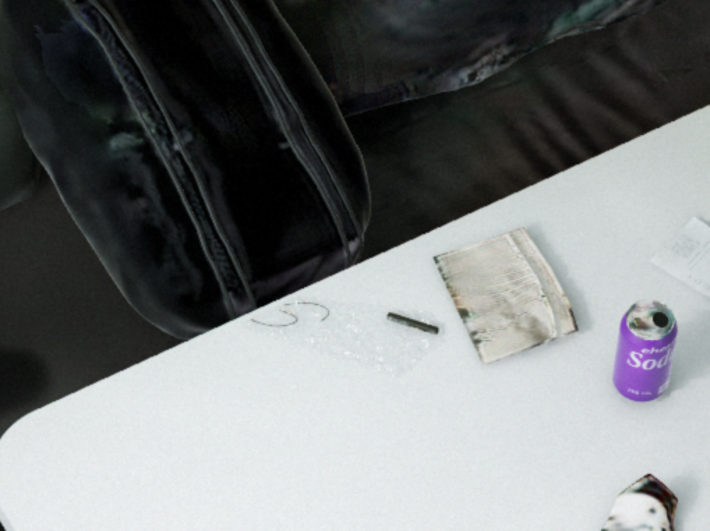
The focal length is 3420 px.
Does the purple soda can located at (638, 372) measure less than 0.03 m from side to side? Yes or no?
No.
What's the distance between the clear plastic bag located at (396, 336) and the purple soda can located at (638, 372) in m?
0.29 m.
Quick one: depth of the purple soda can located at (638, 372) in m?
3.90 m.
